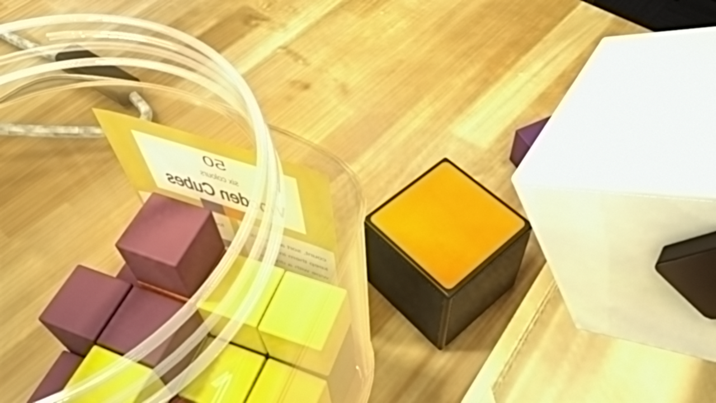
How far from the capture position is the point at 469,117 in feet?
1.289

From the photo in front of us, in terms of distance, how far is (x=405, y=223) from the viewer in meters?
0.282

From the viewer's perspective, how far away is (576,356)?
29.7 cm

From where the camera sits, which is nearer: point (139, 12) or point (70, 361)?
point (70, 361)

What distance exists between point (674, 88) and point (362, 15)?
1.009 ft

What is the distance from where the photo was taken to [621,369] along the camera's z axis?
0.959 feet

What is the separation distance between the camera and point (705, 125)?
0.162m

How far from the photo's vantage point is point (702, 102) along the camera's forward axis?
0.169 metres

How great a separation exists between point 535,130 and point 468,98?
65mm

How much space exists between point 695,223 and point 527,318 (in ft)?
0.338

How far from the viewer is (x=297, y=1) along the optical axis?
1.536ft

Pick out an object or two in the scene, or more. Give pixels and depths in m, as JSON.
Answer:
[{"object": "plum block", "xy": [164, 259], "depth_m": 0.217}]

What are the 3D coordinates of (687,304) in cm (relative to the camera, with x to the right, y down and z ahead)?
(9.1, 2.8, 17.7)

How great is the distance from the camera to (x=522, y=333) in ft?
0.827

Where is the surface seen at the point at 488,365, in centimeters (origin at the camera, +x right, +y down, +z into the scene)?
(4.8, 6.1, 23.7)

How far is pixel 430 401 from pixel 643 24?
58.81 inches

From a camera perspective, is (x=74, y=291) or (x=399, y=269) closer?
(x=74, y=291)
